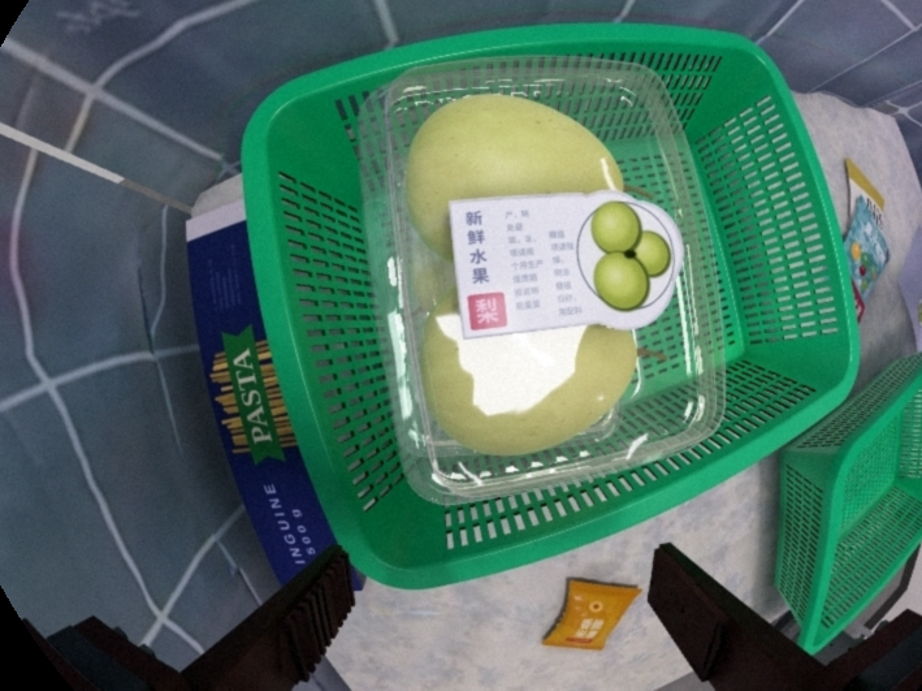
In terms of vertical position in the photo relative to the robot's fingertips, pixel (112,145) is further up.
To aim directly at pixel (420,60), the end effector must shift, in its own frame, up.
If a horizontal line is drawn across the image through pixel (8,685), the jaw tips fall above it.
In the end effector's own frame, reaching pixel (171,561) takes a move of 224 mm to the left, 78 mm down and 74 mm forward.
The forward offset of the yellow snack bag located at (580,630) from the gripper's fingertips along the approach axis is 165 mm.
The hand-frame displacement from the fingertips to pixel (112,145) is 221 mm to the left, 182 mm up and 10 mm forward.
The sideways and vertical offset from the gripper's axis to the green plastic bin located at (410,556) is 43 mm to the left and 27 mm down.
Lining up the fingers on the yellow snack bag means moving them 68 mm to the right and 158 mm down.
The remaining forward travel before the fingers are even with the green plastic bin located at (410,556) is 67 mm.
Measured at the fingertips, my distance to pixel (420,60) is 217 mm.
